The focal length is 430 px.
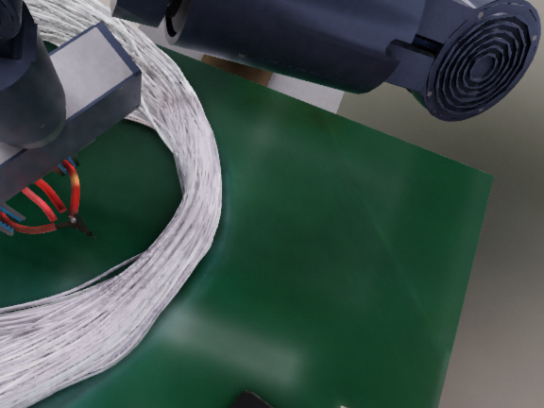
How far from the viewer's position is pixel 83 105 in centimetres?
30.3

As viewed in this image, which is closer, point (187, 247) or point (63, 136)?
point (63, 136)

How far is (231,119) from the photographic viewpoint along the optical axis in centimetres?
64.6

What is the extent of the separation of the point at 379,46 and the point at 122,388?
1.523ft

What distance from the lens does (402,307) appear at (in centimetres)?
56.9

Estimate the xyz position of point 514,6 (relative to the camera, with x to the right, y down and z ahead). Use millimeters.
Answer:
(132, -106, 253)

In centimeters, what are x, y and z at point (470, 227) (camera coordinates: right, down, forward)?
(28.5, 3.6, 62.6)

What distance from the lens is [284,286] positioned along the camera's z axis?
0.561 m

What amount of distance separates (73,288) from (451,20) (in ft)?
1.610

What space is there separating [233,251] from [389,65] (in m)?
0.387

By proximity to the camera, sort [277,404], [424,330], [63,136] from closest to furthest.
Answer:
[63,136]
[277,404]
[424,330]

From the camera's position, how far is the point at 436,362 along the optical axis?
0.547m

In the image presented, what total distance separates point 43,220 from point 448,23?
51.3 cm

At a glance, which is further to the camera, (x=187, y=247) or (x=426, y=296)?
(x=426, y=296)

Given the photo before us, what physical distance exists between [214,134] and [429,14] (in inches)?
16.73

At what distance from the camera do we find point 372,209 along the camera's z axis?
0.619 m

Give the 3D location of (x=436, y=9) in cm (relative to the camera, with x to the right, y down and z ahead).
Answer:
(8.6, -9.9, 24.2)

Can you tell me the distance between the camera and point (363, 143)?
0.658 meters

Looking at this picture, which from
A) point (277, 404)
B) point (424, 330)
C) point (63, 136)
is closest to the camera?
point (63, 136)

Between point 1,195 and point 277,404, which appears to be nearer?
point 1,195

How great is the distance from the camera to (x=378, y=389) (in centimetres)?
52.5

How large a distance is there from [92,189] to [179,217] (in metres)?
0.139

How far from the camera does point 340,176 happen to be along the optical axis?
24.90 inches
